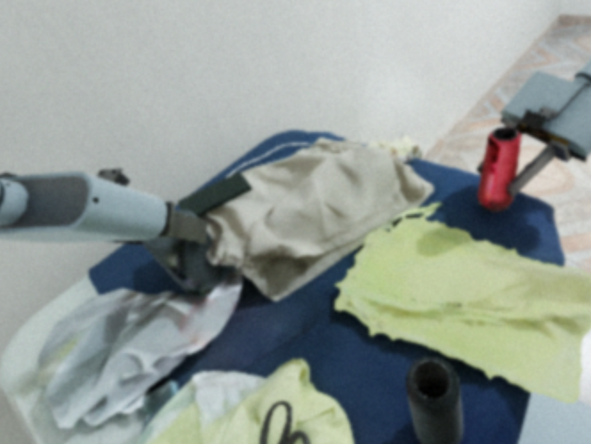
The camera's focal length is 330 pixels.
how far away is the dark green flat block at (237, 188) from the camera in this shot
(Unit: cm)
59.9cm
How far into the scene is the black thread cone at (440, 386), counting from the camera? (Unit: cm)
32.1cm
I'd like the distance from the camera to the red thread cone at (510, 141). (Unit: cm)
40.3cm
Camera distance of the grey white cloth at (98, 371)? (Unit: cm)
51.8cm
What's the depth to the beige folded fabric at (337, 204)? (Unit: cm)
56.3cm
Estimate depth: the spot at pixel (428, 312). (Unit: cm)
42.4cm
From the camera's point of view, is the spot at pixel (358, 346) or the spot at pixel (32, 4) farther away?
the spot at pixel (32, 4)
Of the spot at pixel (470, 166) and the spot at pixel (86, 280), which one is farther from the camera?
the spot at pixel (470, 166)
